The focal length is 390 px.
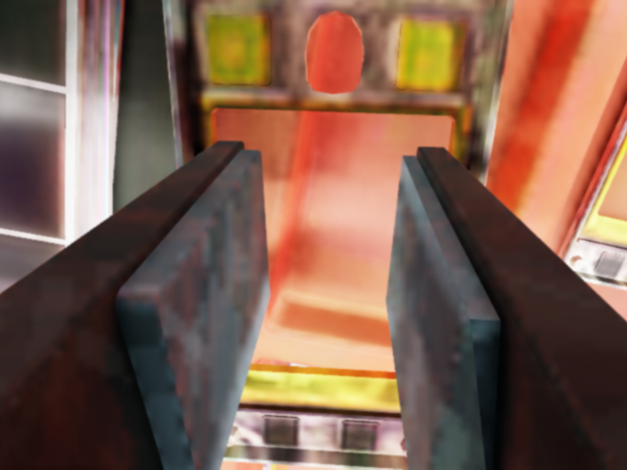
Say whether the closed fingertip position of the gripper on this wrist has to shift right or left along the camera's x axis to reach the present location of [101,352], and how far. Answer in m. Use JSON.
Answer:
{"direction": "left", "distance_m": 0.017}

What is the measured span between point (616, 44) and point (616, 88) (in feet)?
0.069

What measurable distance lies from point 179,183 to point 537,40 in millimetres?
108

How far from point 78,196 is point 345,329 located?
0.399ft

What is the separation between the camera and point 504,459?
25 millimetres

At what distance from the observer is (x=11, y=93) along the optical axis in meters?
0.145

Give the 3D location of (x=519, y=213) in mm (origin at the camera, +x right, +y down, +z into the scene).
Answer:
(57, -6, 106)

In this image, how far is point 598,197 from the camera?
0.378ft

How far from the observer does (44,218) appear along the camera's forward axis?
16.1 centimetres

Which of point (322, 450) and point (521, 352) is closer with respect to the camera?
point (521, 352)

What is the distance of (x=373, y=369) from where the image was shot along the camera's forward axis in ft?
0.407

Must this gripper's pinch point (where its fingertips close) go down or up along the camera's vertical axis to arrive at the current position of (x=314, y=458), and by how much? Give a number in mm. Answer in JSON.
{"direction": "down", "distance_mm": 47}

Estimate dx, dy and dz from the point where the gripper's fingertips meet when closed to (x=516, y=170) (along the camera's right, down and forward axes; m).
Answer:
(0.055, -0.018, 0.041)

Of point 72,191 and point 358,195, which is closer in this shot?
point 358,195

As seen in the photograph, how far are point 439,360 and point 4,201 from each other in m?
0.185

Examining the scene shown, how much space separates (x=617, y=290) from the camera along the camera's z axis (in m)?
0.127

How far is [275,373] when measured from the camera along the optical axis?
77 mm

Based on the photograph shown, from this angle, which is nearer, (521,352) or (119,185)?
(521,352)

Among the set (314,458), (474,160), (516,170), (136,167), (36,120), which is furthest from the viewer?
(136,167)

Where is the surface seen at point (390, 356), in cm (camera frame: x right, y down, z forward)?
(2.4, 3.9, 12.2)

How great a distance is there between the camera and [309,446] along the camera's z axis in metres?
0.082

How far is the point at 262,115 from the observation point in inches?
4.00

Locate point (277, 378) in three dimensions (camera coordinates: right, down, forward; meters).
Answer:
(-0.007, 0.028, 0.077)

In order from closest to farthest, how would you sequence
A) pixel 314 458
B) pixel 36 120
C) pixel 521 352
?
1. pixel 521 352
2. pixel 314 458
3. pixel 36 120

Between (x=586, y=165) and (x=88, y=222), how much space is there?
18.5 cm

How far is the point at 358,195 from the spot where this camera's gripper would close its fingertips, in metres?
0.057
